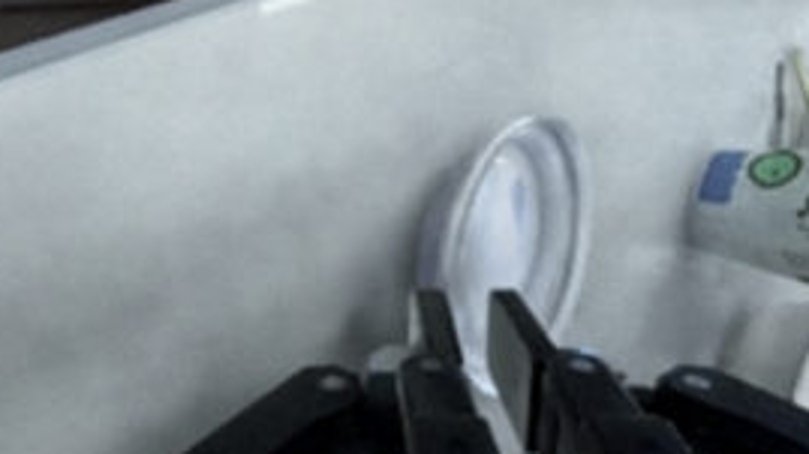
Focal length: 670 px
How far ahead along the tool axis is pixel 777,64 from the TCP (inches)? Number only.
12.1
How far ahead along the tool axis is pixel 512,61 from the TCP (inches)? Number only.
3.0
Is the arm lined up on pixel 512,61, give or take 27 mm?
No.
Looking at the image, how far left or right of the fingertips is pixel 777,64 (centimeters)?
right by 26.0
